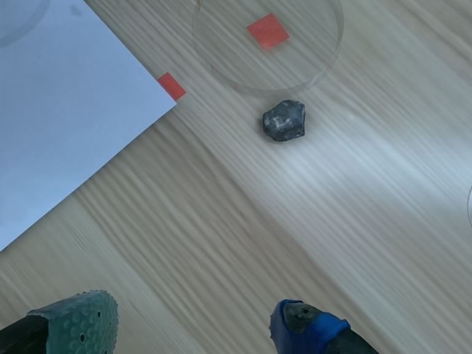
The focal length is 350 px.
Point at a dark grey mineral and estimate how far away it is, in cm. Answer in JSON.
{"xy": [278, 128], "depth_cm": 20.8}
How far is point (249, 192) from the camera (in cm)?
21.4
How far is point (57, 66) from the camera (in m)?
0.223
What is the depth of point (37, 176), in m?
0.211
